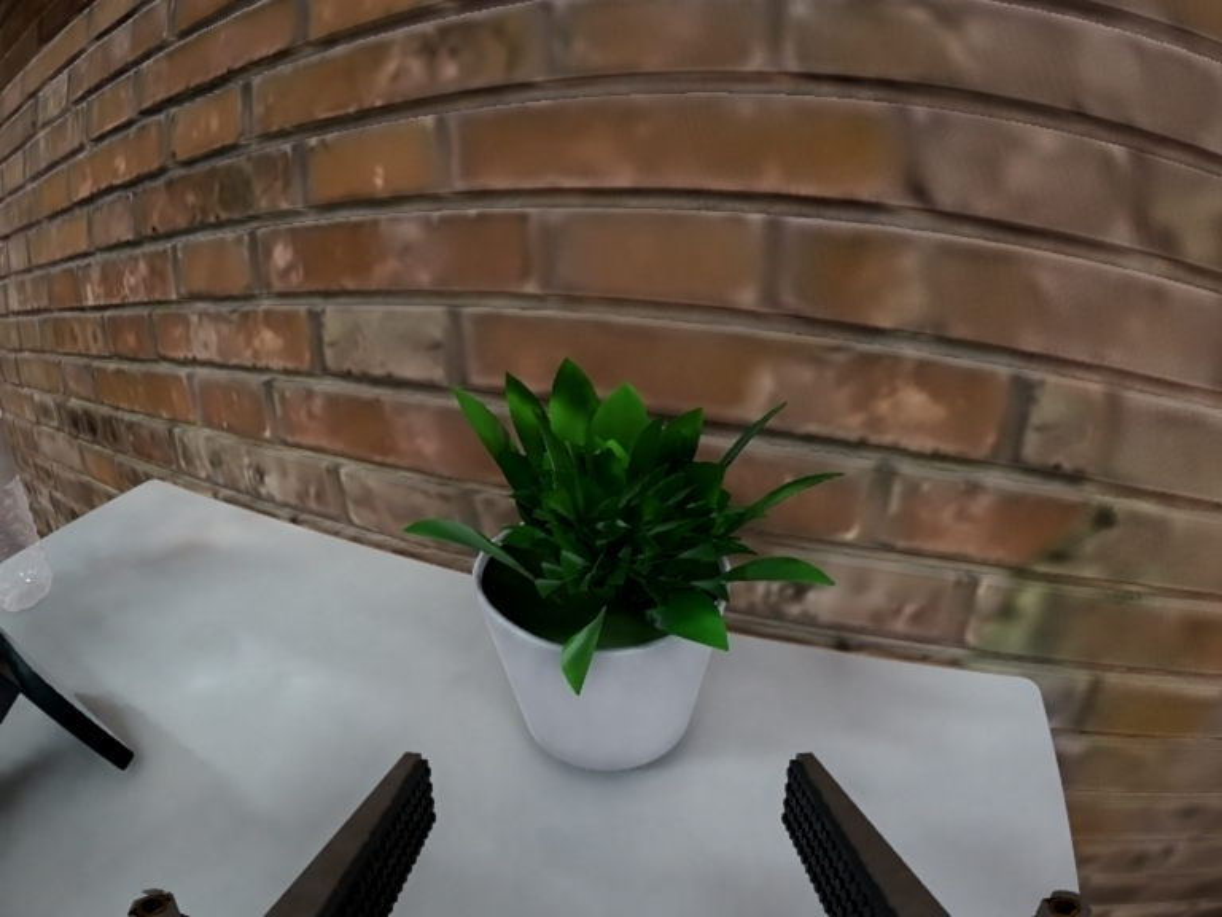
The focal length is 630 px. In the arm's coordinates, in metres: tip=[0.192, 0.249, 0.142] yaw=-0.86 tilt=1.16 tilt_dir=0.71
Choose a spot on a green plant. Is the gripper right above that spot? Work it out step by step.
Green plant: at (635, 591)
Spot straight below the gripper: (609, 915)
Gap right in the picture ≈ 0.010 m
Gap up in the picture ≈ 0.099 m
Picture right, in the arm's axes = (cos(yaw), sin(yaw)) = (cos(-0.86), sin(-0.86)) = (0.652, -0.758)
Picture up, in the arm's axes = (-sin(yaw), cos(yaw)) = (0.758, 0.652)
Move = gap right * picture right + gap up * picture up = 0.010 * (0.652, -0.758) + 0.099 * (0.758, 0.652) = (0.082, 0.057) m
New position = tip + move = (0.192, 0.249) + (0.082, 0.057) = (0.274, 0.306) m
Distance to move = sqrt(0.082^2 + 0.057^2) = 0.100 m
Lined up (within 0.02 m)? 0.100 >= 0.02, so no
